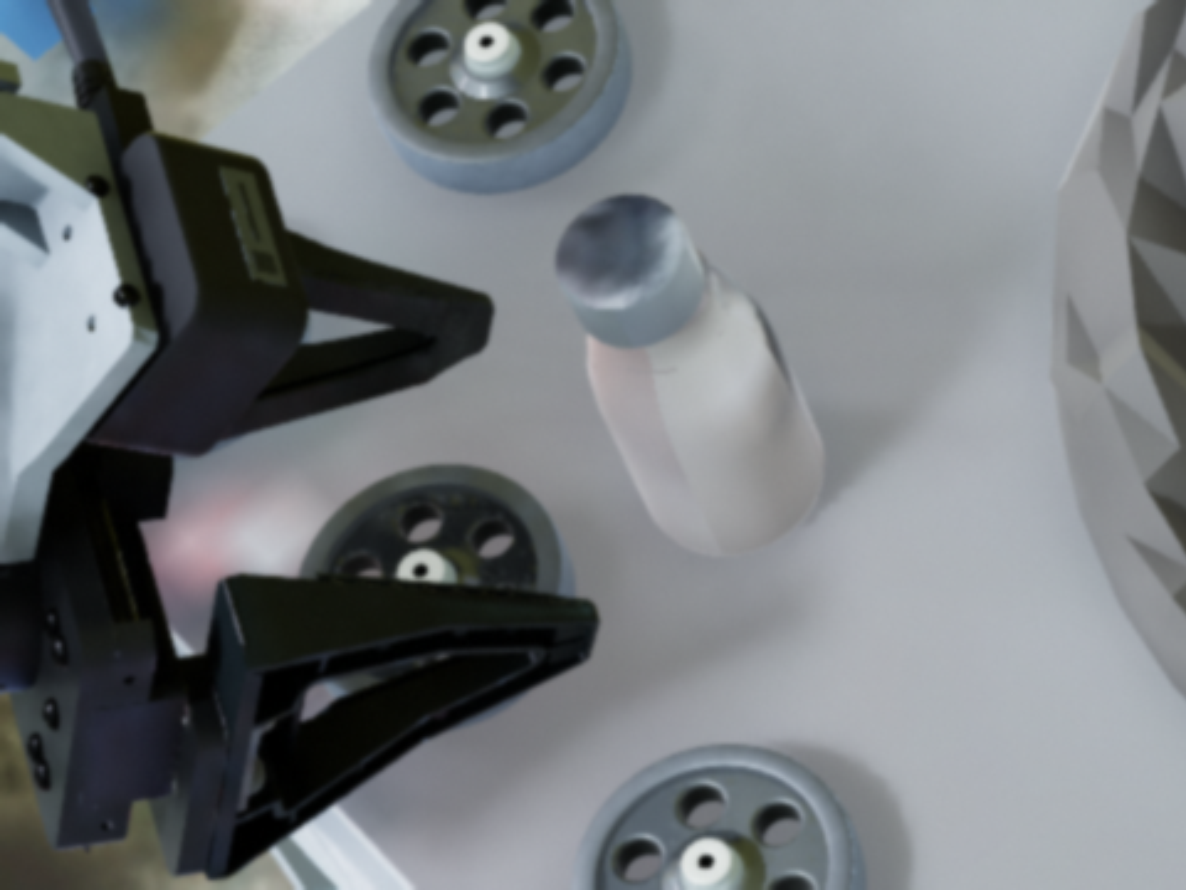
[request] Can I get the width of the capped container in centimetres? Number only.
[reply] 3.6
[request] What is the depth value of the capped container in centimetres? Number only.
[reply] 96.5
